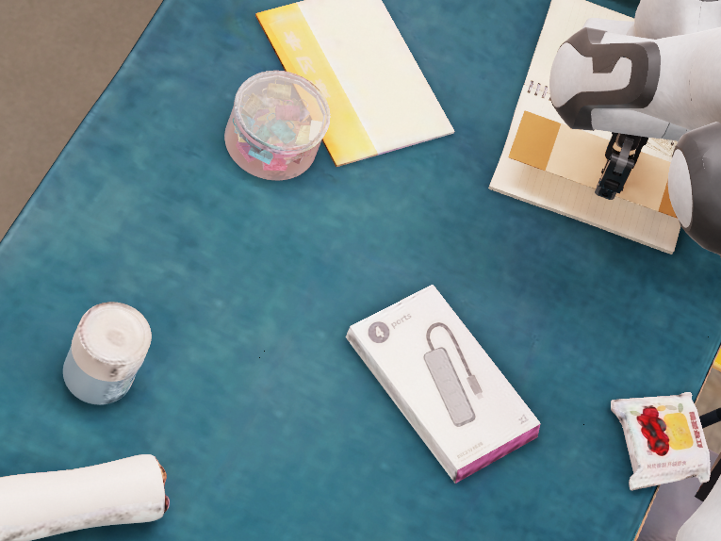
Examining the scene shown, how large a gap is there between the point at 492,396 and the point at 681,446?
202mm

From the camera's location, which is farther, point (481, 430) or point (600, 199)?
point (600, 199)

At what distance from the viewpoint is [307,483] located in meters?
2.78

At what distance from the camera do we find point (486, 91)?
310.1 centimetres

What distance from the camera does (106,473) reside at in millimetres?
2670

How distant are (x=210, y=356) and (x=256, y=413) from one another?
77 millimetres

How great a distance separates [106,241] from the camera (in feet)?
9.46

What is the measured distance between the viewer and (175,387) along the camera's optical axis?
2808mm

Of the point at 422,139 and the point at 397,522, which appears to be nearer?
the point at 397,522

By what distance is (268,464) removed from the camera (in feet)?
9.14

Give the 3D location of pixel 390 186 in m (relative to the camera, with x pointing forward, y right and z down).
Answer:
(3.002, 0.032, -0.091)

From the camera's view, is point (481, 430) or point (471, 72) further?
point (471, 72)

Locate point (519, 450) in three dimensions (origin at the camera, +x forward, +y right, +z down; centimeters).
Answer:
(286.1, 16.3, 18.4)

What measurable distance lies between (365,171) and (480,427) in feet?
1.10

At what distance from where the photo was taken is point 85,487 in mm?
2656

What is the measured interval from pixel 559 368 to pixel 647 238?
0.20m

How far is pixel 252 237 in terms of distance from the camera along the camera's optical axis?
9.602ft
